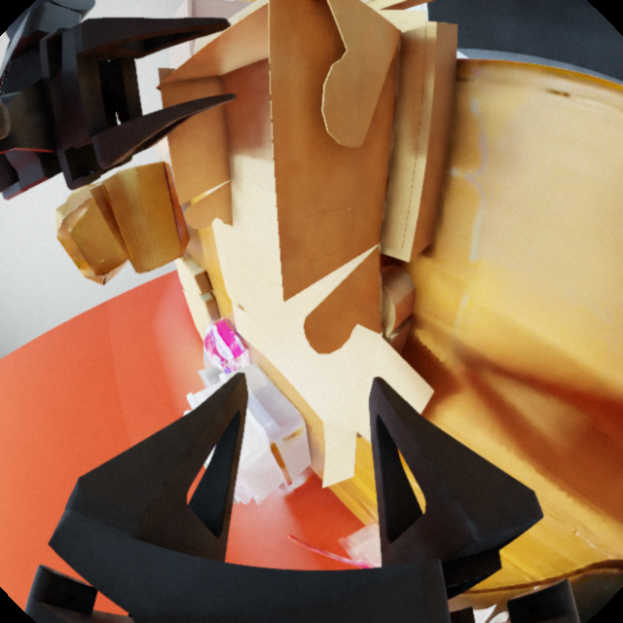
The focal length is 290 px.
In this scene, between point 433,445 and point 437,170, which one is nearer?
point 433,445

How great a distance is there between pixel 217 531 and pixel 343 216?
119 millimetres

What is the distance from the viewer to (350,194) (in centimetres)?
9.6

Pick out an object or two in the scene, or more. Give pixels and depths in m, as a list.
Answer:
- brown cardboard box [315, 223]: 0.093 m

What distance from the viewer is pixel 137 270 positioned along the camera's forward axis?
1.438 ft

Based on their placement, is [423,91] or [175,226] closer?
[423,91]

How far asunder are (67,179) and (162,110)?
0.224ft

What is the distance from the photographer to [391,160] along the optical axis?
0.098 meters

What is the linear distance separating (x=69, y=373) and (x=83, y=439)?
34.4 cm

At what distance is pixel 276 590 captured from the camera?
28mm

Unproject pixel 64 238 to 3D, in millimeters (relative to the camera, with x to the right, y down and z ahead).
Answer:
(-457, -134, 380)

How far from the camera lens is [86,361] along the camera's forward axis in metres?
0.816

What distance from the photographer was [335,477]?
0.204 metres

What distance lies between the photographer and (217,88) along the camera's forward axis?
0.165 meters

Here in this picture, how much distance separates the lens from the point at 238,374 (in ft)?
0.342

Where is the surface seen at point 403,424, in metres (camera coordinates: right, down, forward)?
(0.025, 0.031, 0.072)

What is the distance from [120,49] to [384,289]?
0.199 m

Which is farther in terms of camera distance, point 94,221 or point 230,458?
point 94,221
